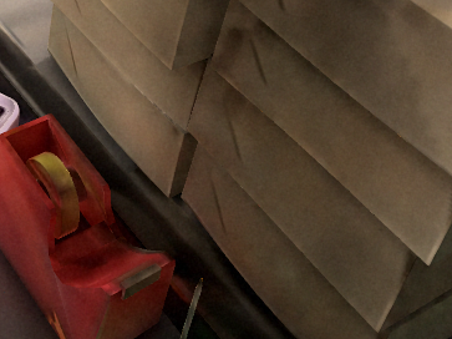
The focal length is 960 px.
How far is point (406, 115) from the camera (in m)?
0.45
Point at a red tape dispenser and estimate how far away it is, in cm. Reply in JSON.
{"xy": [113, 284], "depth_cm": 54.0}
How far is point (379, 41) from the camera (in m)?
0.45
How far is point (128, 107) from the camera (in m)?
0.66
